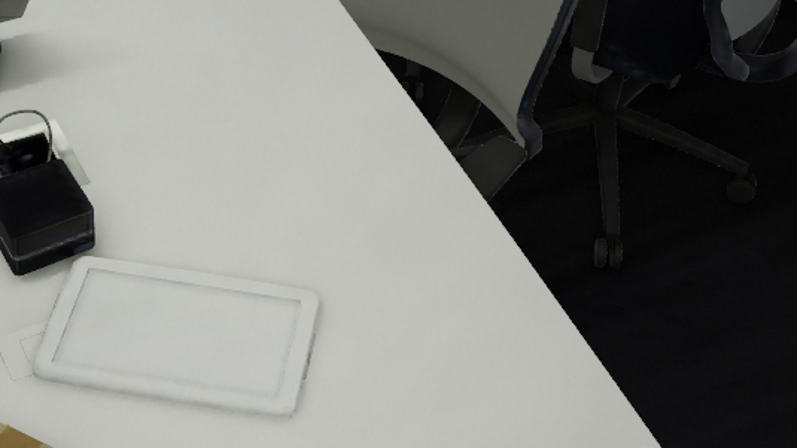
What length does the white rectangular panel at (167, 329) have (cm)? 34 cm.
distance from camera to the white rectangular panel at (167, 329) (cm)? 179 cm.
